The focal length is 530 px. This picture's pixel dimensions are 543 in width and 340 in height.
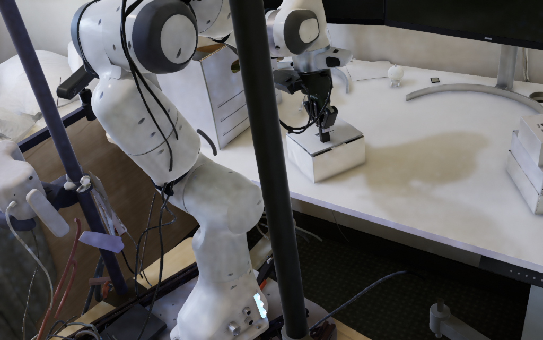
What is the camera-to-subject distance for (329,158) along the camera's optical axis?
1260 mm

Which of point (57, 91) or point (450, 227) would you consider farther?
point (57, 91)

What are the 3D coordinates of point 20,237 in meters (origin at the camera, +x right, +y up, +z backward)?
(-0.736, -0.197, -1.553)

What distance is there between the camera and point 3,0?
91.9 centimetres

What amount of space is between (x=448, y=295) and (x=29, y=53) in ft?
5.785

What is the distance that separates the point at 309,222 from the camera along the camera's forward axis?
8.129ft

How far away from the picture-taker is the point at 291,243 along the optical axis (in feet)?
2.118

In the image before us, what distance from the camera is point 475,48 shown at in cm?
160.5

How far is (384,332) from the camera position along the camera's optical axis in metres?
2.002

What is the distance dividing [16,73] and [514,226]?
2.287 m

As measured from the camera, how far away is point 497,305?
2036 mm

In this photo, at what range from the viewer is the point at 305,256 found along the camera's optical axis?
2.391m

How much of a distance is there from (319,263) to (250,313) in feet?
4.199

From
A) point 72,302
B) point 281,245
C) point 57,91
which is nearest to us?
point 281,245

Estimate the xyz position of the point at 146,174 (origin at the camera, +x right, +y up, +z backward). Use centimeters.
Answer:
(-46.1, -1.7, -194.1)

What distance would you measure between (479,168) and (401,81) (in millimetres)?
502

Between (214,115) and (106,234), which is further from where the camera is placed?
(214,115)

